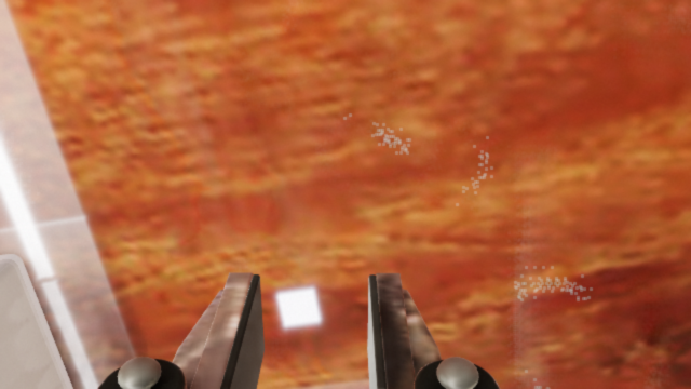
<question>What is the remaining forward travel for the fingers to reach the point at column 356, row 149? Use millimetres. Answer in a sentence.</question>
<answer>For the fingertips to be even with the point at column 356, row 149, the arm must advance 92 mm.</answer>
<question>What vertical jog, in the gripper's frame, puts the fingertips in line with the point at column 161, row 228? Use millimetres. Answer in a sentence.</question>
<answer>The gripper's vertical error to the point at column 161, row 228, expressed in its own frame, is 23 mm down.</answer>
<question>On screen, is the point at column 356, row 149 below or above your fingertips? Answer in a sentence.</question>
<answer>In the image, the point at column 356, row 149 is above the fingertips.</answer>
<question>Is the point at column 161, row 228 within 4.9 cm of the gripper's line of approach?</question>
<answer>no</answer>
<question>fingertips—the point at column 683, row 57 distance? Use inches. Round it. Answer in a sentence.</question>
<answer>The point at column 683, row 57 is located 6 in from the end effector's fingertips.</answer>
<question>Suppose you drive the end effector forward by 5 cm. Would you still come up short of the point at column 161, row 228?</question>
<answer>yes</answer>
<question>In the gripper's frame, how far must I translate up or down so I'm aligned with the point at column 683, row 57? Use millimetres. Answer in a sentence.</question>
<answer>The up/down move of the end effector in its own frame that lines it up with the point at column 683, row 57 is 40 mm up.</answer>
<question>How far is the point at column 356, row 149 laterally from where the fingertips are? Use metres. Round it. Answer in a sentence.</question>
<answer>The left/right displacement of the point at column 356, row 149 relative to the tool tip is 0.01 m right.</answer>
